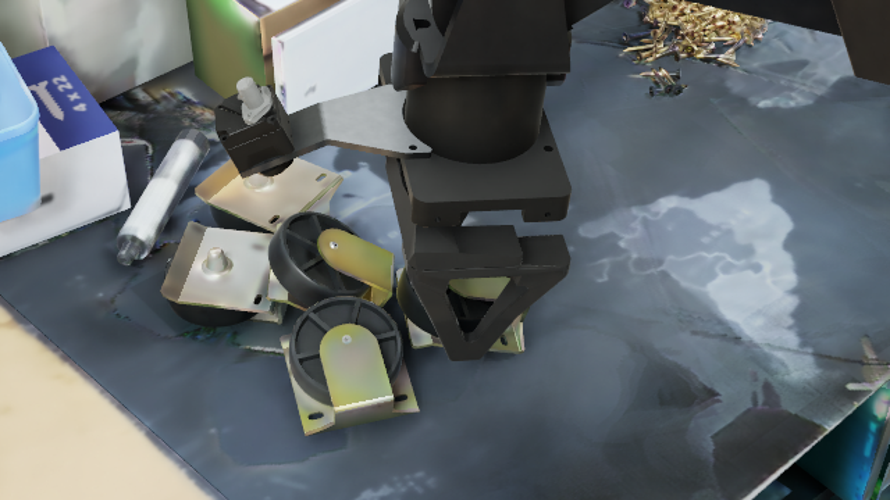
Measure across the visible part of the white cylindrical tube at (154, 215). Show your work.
Real size: about 1.7 cm
Edge pixels: (136, 205), (166, 223)
Size in pixels = sqrt((166 - 136)^2 + (223 - 205)^2) = 35 px
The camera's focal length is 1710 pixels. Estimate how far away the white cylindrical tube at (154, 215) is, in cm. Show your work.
Depth = focal length * real size / size in pixels = 1710 * 1.7 / 35 = 83.1 cm
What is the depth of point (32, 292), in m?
0.808
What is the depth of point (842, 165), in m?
0.877
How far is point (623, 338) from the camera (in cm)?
78.6
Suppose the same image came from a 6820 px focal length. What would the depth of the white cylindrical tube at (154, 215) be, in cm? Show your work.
Depth = focal length * real size / size in pixels = 6820 * 1.7 / 35 = 331.3 cm
